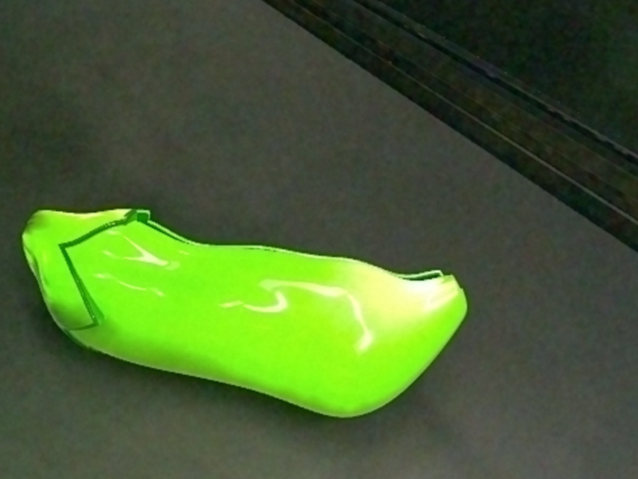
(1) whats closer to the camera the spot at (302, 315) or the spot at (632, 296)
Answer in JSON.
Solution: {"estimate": "spot at (302, 315)"}
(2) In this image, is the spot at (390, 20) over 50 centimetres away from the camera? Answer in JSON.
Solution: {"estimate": false}
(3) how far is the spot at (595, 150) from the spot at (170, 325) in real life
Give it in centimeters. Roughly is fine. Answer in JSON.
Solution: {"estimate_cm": 15}
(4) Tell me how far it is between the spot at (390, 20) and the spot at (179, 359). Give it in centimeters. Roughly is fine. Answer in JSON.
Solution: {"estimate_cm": 20}
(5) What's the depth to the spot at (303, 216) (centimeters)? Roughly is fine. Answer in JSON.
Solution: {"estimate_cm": 16}
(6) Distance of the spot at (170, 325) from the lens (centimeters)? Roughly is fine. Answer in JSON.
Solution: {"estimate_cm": 10}
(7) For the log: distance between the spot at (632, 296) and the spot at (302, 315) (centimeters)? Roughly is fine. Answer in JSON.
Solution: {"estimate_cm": 11}
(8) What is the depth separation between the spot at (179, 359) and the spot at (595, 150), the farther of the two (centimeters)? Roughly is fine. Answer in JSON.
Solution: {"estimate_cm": 8}
